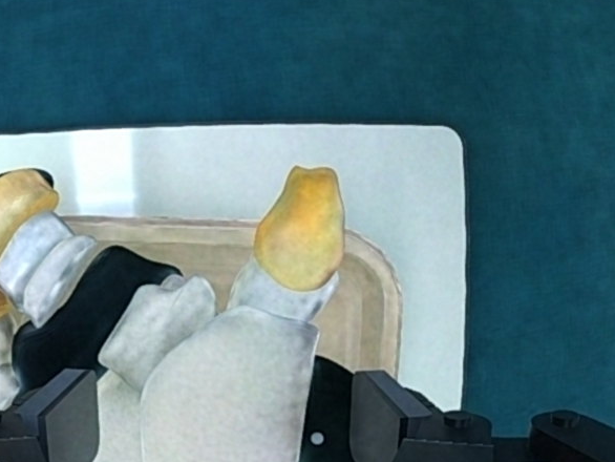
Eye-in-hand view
Input: For the fingers to point straight at point (341, 141), how much horizontal and vertical travel is needed (m)?
Output: The move is 0.055 m right and 0.086 m up.
Input: For the fingers to point straight at point (156, 358), how much horizontal and vertical travel is needed (m)?
Output: The move is 0.018 m left and 0.011 m up.
Input: How much further along its pointing direction must the tool tip go to reach the level of point (346, 399) (m)?
Output: That'd be 0.020 m.
Input: In this picture, how far from the camera is point (341, 141) (m)?
Output: 0.258 m, roughly.
Input: Checking alignment with point (346, 399): does the arm go left or right?
Output: Right.
Input: How far forward, along the gripper's axis, is point (156, 358) from the tips of the jaws (m)?
Output: Still 0.013 m.
